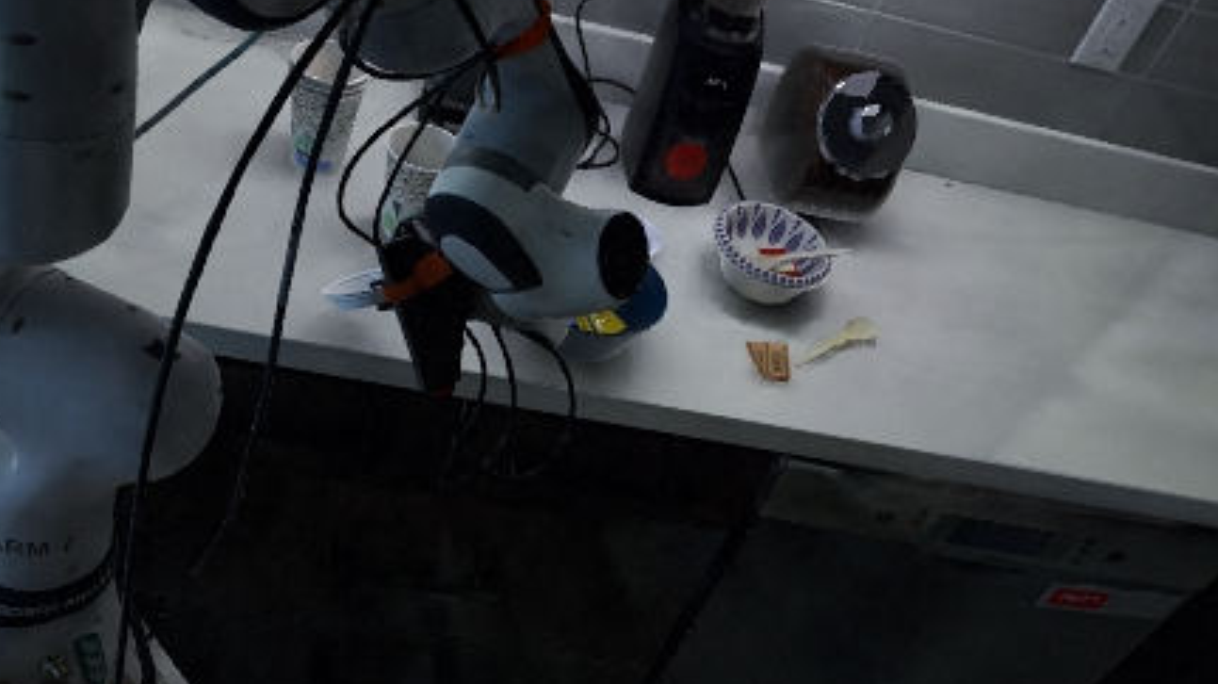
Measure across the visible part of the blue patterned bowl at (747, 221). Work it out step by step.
Actual span ≈ 15.0 cm
Edges: (721, 211), (827, 275)
Span in pixels = √((827 - 721)² + (275 - 211)²) = 124 px
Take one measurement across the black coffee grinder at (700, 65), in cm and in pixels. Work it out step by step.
Actual span ≈ 14.3 cm
Edges: (650, 45), (754, 86)
Span in pixels = √((754 - 650)² + (86 - 45)²) = 112 px
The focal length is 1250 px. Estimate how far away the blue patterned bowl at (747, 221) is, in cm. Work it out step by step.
Distance = focal length · actual span / span in pixels = 1250 · 15.0 / 124 = 151.2 cm
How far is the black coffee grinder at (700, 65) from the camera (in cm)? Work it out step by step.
Distance = focal length · actual span / span in pixels = 1250 · 14.3 / 112 = 159.6 cm
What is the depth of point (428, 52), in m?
0.770
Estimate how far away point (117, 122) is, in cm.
67.4
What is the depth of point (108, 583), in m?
0.979
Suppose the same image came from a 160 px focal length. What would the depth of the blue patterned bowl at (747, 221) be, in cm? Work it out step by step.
Distance = focal length · actual span / span in pixels = 160 · 15.0 / 124 = 19.4 cm
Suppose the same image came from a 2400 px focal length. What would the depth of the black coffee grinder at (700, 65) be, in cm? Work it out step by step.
Distance = focal length · actual span / span in pixels = 2400 · 14.3 / 112 = 306.4 cm
